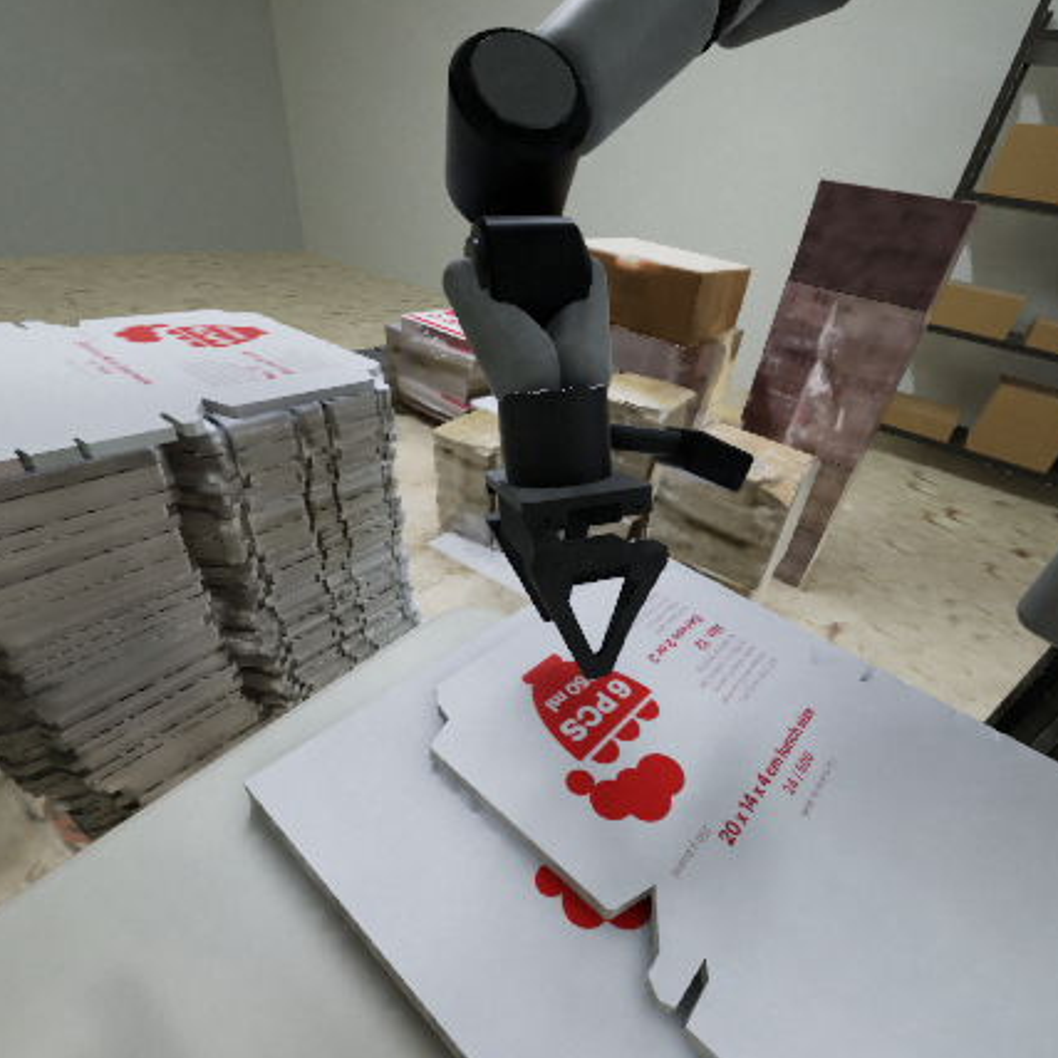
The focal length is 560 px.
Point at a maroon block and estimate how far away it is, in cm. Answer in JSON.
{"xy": [831, 367], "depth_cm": 145.7}
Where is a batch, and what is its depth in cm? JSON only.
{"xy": [340, 405], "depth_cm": 50.2}
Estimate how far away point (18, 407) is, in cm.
38.6
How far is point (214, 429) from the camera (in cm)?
42.5
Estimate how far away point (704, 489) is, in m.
1.22
